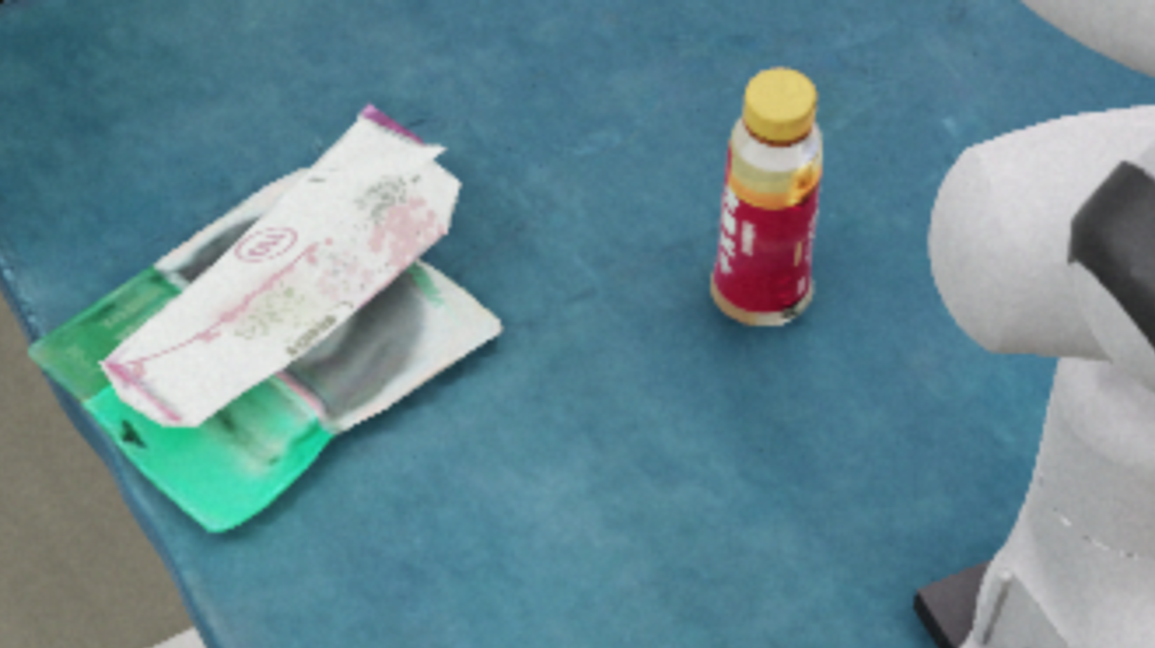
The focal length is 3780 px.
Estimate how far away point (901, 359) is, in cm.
211.5
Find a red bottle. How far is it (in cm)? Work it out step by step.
Position in the image: (768, 243)
Opposite edges: (721, 218), (814, 226)
Span in pixels = sqrt((814 - 721)^2 + (226 - 218)^2) = 93 px
True span ≈ 5.1 cm
Distance = focal length * true span / span in pixels = 3780 * 5.1 / 93 = 207.3 cm
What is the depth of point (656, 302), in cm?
214.4
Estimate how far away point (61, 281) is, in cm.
217.0
